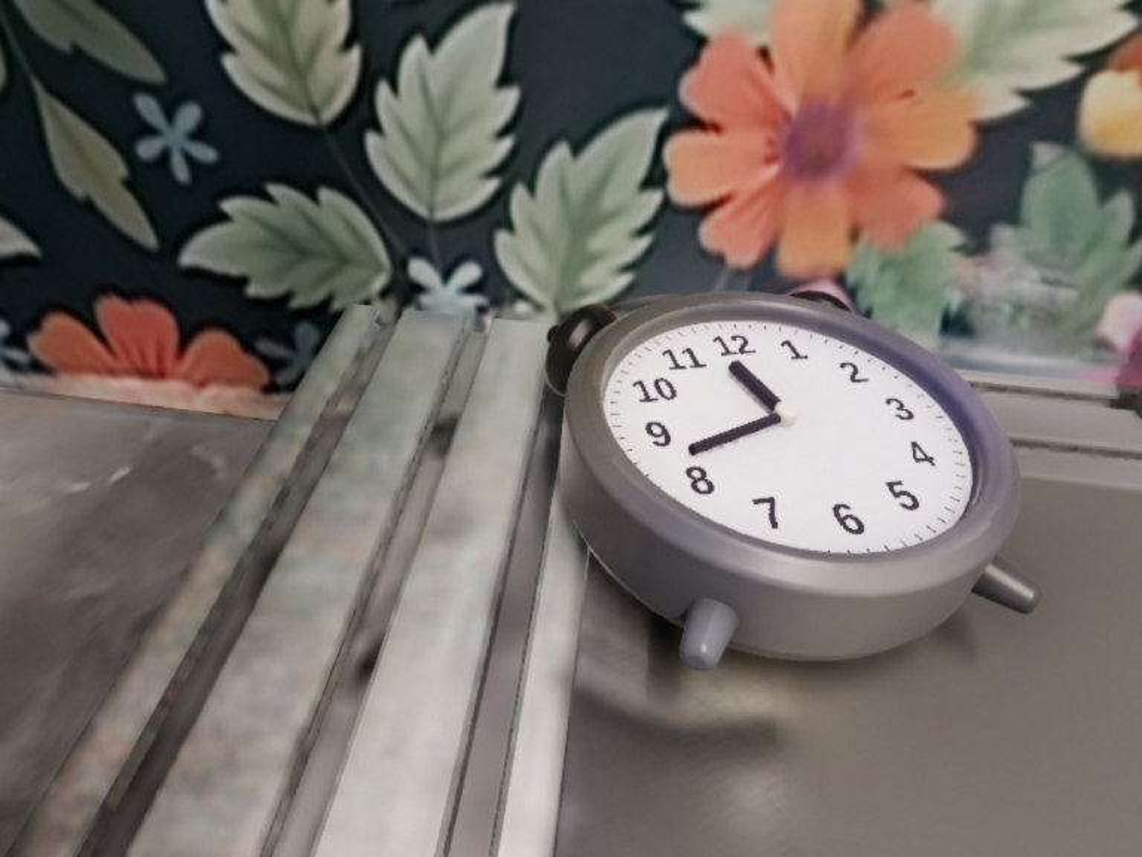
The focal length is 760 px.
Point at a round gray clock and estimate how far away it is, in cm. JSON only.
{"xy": [683, 475], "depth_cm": 16.4}
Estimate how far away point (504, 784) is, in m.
0.14
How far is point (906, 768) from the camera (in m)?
0.15
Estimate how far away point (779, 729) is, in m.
0.16
